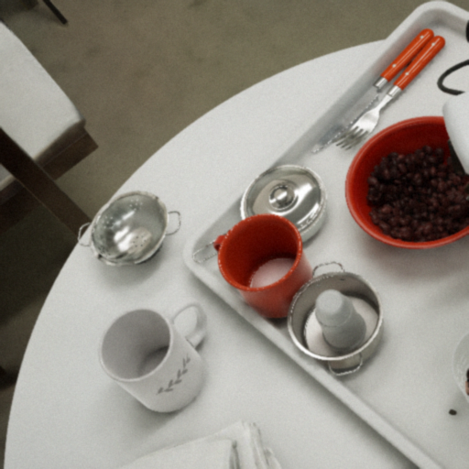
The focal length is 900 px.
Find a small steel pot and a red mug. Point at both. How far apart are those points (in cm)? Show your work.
Small steel pot: at (302, 318), depth ≈ 95.7 cm
Red mug: at (255, 243), depth ≈ 98.3 cm
Gap across the image ≈ 9.4 cm
Depth gap = 98.3 - 95.7 = 2.6 cm
Straight-line distance = √(gap across the image² + depth gap²) = √(9.4² + 2.6²) = 9.8 cm
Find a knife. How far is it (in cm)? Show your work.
Pixel: (353, 113)
Opposite edges: (317, 151), (431, 30)
Size in the image = √((431 - 317)² + (151 - 30)²) = 166 px
Real size ≈ 20.5 cm
Distance = focal length × real size / size in the image = 900 × 20.5 / 166 = 111.1 cm
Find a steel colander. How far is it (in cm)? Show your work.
Pixel: (127, 227)
Opposite edges: (101, 261), (157, 197)
Size in the image = √((157 - 101)² + (261 - 197)²) = 85 px
Real size ≈ 10.0 cm
Distance = focal length × real size / size in the image = 900 × 10.0 / 85 = 105.9 cm
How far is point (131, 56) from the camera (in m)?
2.31
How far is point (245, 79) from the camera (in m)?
2.15
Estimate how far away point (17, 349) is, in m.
1.97
